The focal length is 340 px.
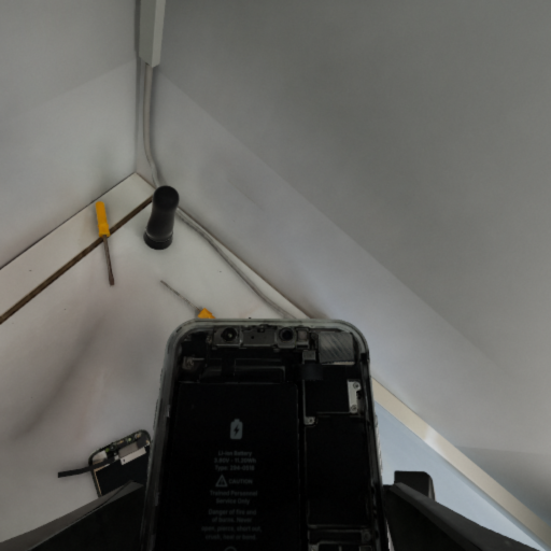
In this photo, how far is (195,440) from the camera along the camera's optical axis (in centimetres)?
11.5

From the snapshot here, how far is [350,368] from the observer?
5.04 inches

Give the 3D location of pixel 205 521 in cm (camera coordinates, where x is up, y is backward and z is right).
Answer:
(-7.6, -10.6, -2.2)

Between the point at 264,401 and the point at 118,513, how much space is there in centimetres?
5.1

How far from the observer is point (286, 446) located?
0.374 feet

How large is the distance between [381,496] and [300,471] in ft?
0.09

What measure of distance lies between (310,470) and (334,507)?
0.01 metres

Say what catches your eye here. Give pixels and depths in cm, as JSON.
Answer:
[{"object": "black rounded cylinder", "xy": [160, 228], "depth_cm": 49.3}, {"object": "yellow flat-head screwdriver", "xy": [100, 215], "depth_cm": 52.4}, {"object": "grey power cord", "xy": [149, 75], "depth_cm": 40.4}]

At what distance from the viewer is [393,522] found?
0.335 ft

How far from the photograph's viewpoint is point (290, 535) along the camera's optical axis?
10.4 cm

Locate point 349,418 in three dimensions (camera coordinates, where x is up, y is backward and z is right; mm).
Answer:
(-49, -118, 25)

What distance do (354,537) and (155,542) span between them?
0.202ft

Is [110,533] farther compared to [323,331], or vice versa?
[323,331]

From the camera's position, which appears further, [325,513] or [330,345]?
[330,345]

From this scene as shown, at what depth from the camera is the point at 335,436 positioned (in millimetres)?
116

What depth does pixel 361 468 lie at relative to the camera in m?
0.11

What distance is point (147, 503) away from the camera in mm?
107

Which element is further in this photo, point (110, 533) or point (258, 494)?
point (258, 494)
